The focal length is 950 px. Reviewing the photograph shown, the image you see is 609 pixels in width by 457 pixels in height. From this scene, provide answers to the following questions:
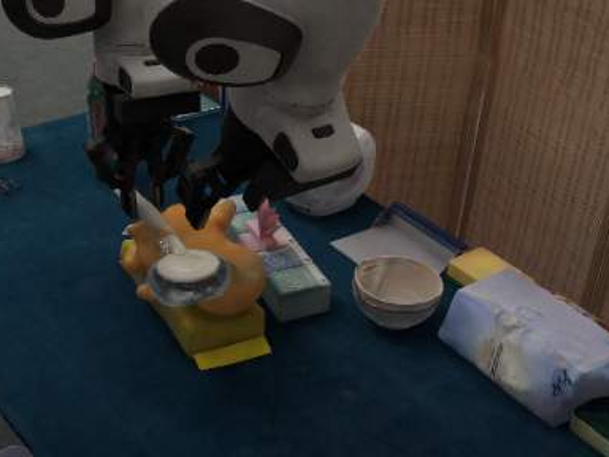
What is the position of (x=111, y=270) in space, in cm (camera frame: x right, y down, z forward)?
(-27.6, 6.0, 135.1)

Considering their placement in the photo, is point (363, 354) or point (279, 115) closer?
point (279, 115)

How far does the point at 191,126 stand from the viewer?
70.10 inches

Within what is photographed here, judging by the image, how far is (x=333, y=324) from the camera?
1.269 m

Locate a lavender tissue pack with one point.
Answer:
(501, 335)

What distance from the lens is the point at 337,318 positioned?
1.282m

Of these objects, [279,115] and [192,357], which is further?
[192,357]

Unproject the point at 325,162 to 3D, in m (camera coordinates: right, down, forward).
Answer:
(0.017, -0.054, 0.771)

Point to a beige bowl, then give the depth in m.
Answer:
(421, 289), 1.294 m

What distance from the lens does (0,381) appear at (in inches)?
44.65

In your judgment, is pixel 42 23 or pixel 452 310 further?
pixel 452 310

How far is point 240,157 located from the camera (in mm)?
830

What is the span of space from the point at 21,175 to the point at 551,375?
932 mm

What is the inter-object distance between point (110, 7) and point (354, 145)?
346mm

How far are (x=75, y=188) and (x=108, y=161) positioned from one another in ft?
0.242

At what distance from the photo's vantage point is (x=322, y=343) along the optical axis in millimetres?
1232

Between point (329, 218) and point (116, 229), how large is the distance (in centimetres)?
33.4

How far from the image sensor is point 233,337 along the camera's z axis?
120.3 centimetres

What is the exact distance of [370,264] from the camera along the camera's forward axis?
1.300 meters
